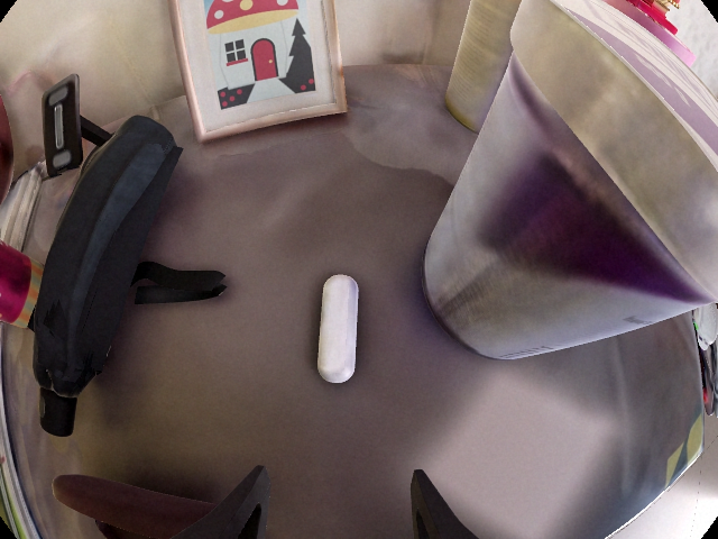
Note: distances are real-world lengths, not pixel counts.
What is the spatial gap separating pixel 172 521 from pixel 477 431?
195 mm

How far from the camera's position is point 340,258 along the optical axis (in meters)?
0.21

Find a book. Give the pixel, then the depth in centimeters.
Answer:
[39, 182], 24.7 centimeters

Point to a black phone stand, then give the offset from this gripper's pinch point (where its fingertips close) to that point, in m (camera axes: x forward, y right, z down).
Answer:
(58,156), offset (0.090, -0.307, -0.198)

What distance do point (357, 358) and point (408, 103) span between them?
0.25 meters

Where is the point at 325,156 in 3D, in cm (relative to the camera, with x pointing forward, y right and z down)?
(24.9, -2.9, -9.9)

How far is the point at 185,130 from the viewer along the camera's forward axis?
267 mm

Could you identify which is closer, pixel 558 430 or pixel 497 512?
pixel 497 512

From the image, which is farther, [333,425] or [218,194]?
[218,194]

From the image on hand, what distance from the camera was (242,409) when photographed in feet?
0.58

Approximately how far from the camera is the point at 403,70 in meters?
0.30

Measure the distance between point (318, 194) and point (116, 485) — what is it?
273 mm

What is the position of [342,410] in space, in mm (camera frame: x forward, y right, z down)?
(178, -10, 90)

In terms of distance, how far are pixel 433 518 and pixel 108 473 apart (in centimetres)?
26.3

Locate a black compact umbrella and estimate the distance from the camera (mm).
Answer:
(111, 207), 165 mm

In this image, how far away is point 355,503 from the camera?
0.507ft

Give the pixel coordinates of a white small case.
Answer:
(334, 331)

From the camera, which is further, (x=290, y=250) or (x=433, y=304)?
(x=290, y=250)

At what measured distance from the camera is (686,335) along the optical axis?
189 millimetres

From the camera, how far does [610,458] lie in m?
0.15

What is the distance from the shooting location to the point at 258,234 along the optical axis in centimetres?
22.1
